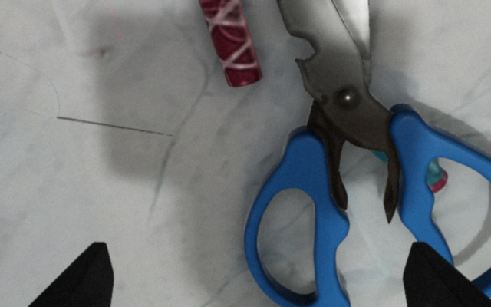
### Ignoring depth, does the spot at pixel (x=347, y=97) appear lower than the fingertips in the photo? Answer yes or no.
No.

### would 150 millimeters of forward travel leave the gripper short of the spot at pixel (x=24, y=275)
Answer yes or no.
No.

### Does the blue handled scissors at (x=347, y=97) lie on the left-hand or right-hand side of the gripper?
right

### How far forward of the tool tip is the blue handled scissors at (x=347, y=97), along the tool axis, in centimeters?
8.3

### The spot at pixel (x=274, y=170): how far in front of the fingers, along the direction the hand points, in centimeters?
8.2

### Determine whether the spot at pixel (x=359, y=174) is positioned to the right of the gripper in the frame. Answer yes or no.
Yes.

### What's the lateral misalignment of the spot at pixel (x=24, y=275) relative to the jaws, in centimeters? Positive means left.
11.6

